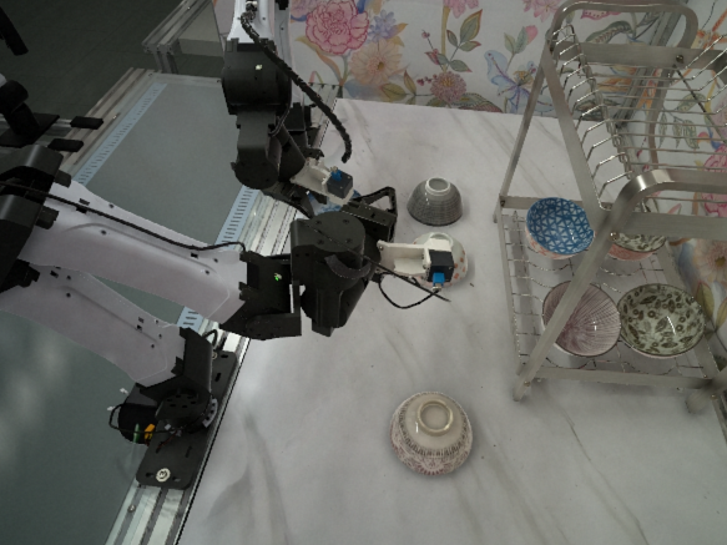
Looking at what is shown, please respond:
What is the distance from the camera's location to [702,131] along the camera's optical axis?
2.904 ft

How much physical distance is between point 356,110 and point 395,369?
2.396 feet

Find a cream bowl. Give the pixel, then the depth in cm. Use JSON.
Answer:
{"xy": [447, 444], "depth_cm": 61.7}

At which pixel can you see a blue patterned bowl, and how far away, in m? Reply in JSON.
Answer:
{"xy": [553, 233], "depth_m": 0.850}

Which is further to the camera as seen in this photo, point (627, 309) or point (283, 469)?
point (627, 309)

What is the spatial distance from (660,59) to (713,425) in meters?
0.53

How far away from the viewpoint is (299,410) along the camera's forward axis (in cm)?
69.7

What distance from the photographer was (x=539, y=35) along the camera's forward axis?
1.11 m

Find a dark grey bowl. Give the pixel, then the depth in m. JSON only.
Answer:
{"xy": [425, 203], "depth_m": 0.924}

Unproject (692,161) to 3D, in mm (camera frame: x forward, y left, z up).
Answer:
(906, -635, 214)

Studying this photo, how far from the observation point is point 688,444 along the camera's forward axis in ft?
2.16

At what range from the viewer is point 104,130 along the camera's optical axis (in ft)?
3.81

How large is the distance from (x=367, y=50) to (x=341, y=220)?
0.89 metres

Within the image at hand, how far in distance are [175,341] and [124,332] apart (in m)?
0.07

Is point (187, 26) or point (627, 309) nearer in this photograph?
point (627, 309)

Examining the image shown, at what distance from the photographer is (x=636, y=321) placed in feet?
2.37

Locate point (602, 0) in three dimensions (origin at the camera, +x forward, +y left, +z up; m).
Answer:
(0.638, -0.323, 0.366)

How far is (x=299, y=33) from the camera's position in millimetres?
1204

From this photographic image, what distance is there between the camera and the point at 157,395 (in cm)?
58.0

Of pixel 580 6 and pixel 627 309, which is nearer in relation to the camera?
pixel 580 6
